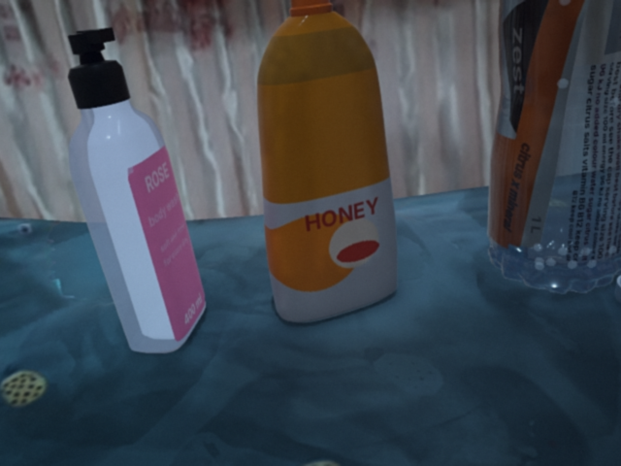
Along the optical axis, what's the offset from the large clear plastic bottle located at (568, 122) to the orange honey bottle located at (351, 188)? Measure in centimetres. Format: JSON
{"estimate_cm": 5.6}
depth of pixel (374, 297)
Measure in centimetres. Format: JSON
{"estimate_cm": 38.0}
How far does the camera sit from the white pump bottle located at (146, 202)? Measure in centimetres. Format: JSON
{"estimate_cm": 31.3}
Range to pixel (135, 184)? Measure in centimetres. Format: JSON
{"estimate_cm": 30.4}
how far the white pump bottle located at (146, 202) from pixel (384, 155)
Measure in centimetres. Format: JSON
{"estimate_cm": 15.6}
